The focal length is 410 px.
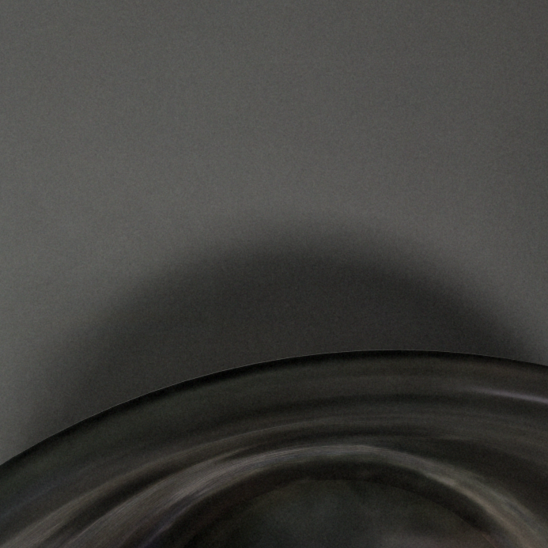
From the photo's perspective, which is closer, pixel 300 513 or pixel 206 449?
pixel 206 449

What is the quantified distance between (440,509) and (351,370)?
0.09 metres

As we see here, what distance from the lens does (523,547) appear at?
11.1cm

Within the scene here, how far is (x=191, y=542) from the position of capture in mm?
117

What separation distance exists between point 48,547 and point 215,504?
0.175 feet

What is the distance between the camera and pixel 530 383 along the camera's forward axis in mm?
57

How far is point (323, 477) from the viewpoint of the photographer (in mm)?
118

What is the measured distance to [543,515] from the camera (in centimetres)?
10.0

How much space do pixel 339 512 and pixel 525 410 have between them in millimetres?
82

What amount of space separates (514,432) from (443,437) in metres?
0.02

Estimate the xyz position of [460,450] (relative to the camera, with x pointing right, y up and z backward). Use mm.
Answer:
(43, -41, -89)

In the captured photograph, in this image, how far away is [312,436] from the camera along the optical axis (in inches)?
3.31

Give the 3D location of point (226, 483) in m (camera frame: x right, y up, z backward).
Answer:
(-0.014, -0.062, -0.114)

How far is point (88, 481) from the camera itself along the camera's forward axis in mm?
58

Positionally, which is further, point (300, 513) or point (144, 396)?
point (300, 513)

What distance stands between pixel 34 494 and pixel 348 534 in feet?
0.31

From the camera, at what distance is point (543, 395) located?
0.186 feet

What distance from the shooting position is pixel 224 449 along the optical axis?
0.247 ft

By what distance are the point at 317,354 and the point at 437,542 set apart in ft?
0.33

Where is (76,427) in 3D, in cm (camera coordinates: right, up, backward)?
(-2.8, -2.3, -5.8)
